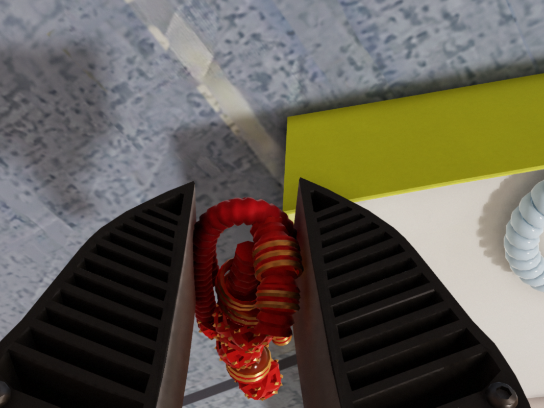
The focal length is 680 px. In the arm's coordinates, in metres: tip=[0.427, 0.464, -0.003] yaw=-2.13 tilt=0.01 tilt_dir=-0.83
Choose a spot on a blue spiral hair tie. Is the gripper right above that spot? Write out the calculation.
Blue spiral hair tie: at (518, 258)
Going straight down, the gripper lands at: (244, 71)
Offset right in the image ≈ 0.078 m
Offset up in the image ≈ -0.054 m
Image right, in the arm's axes = (cos(yaw), sin(yaw)) = (cos(-2.13), sin(-2.13)) = (-0.531, -0.848)
Image up, in the arm's axes = (-sin(yaw), cos(yaw)) = (0.848, -0.531)
Move = offset right × image right + offset up × image up = 0.078 × (-0.531, -0.848) + (-0.054) × (0.848, -0.531) = (-0.087, -0.037) m
New position = tip + move = (0.427, 0.464) + (-0.087, -0.037) = (0.340, 0.427) m
Distance to move = √((-0.087)² + (-0.037)²) = 0.095 m
Lined up (within 0.02 m)? 0.095 ≥ 0.02, so no
